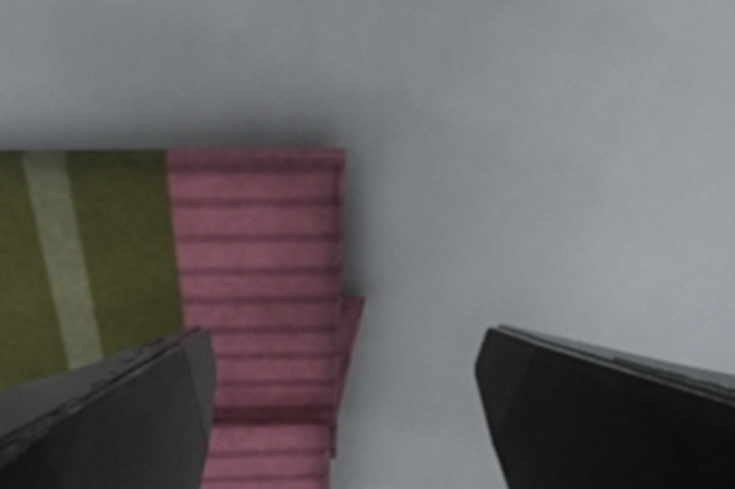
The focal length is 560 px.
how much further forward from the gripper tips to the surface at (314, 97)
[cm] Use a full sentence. Ignoring sideways offset, the surface at (314, 97) is ahead of the fingertips along the gripper's pointing direction by 4 centimetres.
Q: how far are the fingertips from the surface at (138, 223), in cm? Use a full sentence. Measured from the fingertips, the surface at (138, 223) is 5 centimetres away.
